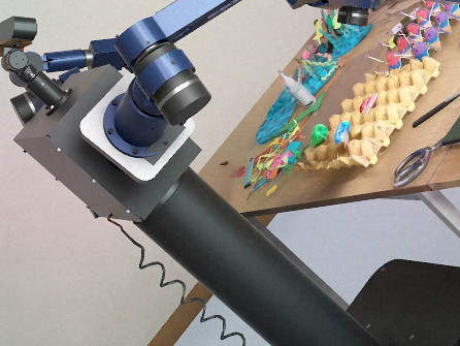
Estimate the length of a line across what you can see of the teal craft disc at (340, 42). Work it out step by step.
True size ≈ 12.1 cm
Edges: (315, 32), (356, 49)
Apparent size = √((356 − 315)² + (49 − 32)²) = 44 px
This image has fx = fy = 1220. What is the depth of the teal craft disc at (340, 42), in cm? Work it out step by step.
Distance = focal length × true size ÷ apparent size = 1220 × 12.1 ÷ 44 = 335.5 cm
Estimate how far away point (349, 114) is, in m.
2.751
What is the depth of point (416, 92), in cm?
259.3
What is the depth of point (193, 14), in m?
2.044
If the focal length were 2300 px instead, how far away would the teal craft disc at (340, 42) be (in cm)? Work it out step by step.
Distance = focal length × true size ÷ apparent size = 2300 × 12.1 ÷ 44 = 632.5 cm
